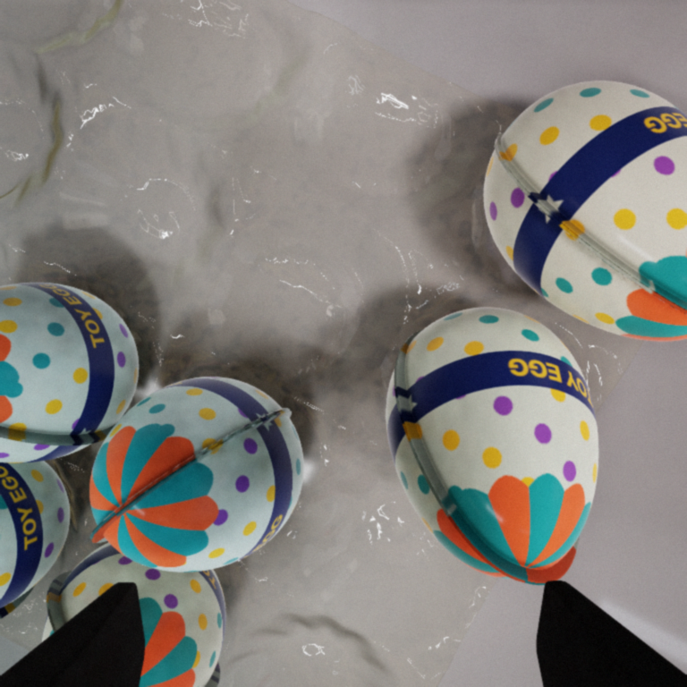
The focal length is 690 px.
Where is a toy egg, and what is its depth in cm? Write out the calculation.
Pixel: (505, 425)
Opposite edges: (491, 307), (491, 575)
Size in the image = 575 - 307 = 268 px
True size ≈ 5.9 cm
Depth = focal length · true size / size in the image = 690 · 5.9 / 268 = 15.2 cm
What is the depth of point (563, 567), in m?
0.146
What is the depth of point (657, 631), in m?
0.203
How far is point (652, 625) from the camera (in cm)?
20.3
